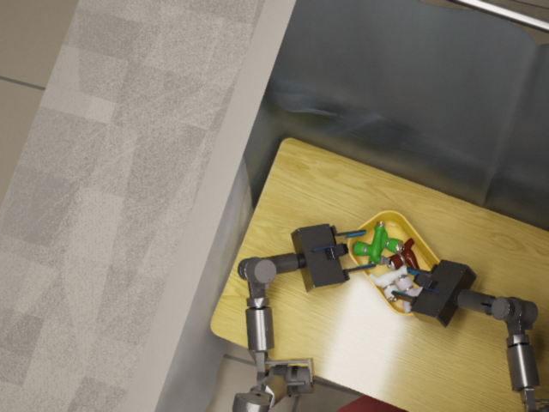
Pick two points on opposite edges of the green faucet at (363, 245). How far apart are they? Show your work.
Physical size: about 7.1 cm
Opposite edges: (351, 248), (381, 243)
Size in the image = sqrt((381 - 351)^2 + (248 - 243)^2) = 30 px
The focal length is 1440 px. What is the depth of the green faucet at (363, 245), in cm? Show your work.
Depth = focal length * physical size / size in the image = 1440 * 7.1 / 30 = 340.8 cm
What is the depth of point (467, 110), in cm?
282.5
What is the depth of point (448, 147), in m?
3.099
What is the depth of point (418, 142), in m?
3.139
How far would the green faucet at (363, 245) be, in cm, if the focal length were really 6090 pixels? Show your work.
Depth = focal length * physical size / size in the image = 6090 * 7.1 / 30 = 1441.3 cm
